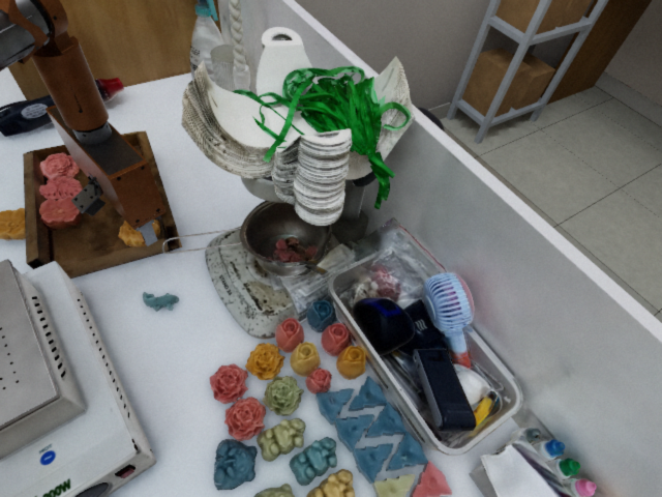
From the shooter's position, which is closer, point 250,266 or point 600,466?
point 600,466

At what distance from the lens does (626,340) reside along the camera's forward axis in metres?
0.343

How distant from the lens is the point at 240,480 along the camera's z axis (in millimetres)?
443

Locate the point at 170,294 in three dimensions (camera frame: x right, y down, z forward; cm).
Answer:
(-23.4, 6.7, 58.1)

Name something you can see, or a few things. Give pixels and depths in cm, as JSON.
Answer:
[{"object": "blue handheld fan", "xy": [450, 291], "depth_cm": 46.7}, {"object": "round metal container", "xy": [278, 235], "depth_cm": 62.5}]

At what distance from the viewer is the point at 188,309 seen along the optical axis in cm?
57.0

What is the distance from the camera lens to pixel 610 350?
1.181 feet

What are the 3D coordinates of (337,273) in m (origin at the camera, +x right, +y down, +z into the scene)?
(0.009, 0.035, 0.546)

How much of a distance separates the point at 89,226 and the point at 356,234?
0.401 meters

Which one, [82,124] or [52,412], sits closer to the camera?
[52,412]

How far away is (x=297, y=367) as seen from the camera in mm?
505

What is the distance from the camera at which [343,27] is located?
145.0 cm

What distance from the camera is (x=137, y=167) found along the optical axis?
429 mm

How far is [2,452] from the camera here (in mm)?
365

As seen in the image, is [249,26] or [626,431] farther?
[249,26]

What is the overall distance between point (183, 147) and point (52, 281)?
371 millimetres

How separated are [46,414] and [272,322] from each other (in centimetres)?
26.2

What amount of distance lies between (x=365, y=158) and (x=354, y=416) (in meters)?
0.318
